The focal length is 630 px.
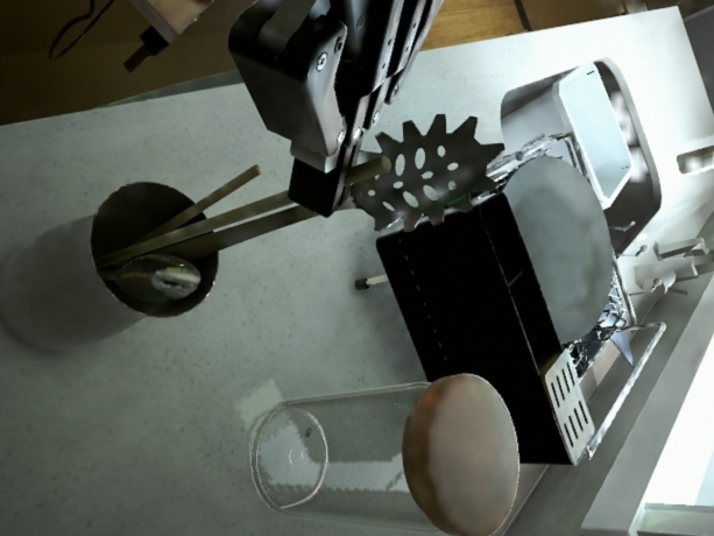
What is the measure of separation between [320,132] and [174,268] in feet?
0.689

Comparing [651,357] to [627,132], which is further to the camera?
[627,132]

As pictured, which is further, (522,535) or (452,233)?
(522,535)

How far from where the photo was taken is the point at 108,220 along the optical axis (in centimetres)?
42.8

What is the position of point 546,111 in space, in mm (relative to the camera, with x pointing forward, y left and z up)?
(1298, -393, 325)

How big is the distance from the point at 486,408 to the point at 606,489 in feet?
1.406

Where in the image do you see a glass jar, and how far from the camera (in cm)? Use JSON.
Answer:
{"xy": [324, 455], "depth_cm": 49.2}

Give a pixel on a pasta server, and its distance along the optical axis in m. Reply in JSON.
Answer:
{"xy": [468, 168], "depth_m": 0.375}

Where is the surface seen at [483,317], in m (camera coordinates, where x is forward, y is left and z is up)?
(0.602, -0.122, -0.048)

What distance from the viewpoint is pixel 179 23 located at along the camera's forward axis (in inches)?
32.37

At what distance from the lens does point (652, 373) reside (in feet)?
3.530

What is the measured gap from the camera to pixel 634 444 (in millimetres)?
875

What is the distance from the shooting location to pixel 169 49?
171.3cm

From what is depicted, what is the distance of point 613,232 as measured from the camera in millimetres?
1513

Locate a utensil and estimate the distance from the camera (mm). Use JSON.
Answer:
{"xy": [171, 237], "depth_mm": 334}

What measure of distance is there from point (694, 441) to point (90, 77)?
1.486 metres

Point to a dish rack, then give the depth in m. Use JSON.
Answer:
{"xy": [615, 328], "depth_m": 0.853}

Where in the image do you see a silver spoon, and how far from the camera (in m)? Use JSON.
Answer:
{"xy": [141, 282], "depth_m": 0.380}

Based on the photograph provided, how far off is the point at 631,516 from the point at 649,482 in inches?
2.71

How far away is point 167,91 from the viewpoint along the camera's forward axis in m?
0.678

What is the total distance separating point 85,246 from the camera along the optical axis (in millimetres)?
342

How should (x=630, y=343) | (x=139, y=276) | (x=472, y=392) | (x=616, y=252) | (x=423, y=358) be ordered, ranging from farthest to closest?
(x=616, y=252), (x=630, y=343), (x=423, y=358), (x=472, y=392), (x=139, y=276)
